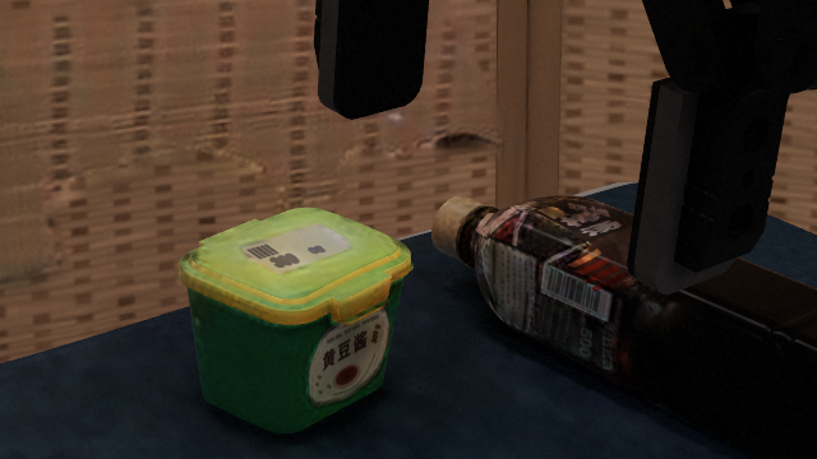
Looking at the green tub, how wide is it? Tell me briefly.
9.3 centimeters wide.
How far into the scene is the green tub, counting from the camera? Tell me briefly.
The camera is 79.1 centimeters from the green tub.
